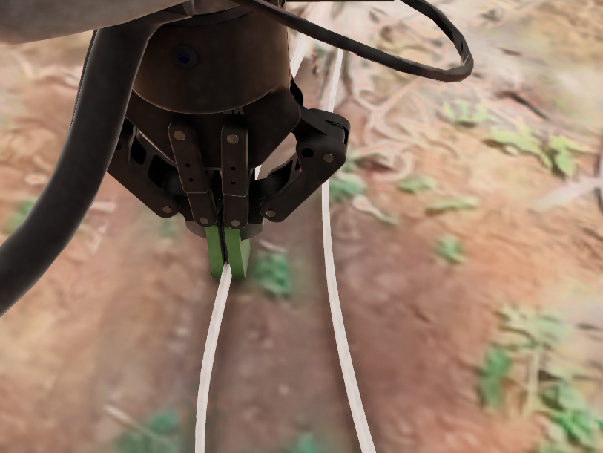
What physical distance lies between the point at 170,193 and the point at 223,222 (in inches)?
1.20

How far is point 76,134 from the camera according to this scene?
1.437 ft

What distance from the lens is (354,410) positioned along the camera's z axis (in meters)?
0.510

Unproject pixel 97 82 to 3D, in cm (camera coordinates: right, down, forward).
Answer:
(-8.1, -5.7, 44.1)

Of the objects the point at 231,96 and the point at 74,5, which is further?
the point at 231,96

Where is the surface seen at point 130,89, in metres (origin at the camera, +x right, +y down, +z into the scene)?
(-0.069, -0.055, 0.451)

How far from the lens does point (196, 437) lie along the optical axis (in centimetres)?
49.3

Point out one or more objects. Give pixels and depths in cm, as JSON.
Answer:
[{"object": "long pale slivers", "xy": [363, 422], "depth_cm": 49.8}]

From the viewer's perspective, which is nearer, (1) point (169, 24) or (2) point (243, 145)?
(1) point (169, 24)

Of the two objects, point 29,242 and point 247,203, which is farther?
point 247,203

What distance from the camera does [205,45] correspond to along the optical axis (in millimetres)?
452

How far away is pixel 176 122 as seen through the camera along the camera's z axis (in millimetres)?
509

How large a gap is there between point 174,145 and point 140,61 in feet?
0.242

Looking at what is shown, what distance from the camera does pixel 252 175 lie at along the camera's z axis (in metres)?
0.559

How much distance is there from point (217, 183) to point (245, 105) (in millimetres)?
73

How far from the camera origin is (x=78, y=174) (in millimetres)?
432

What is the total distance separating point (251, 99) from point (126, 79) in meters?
0.059

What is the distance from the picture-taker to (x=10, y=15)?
0.293 metres
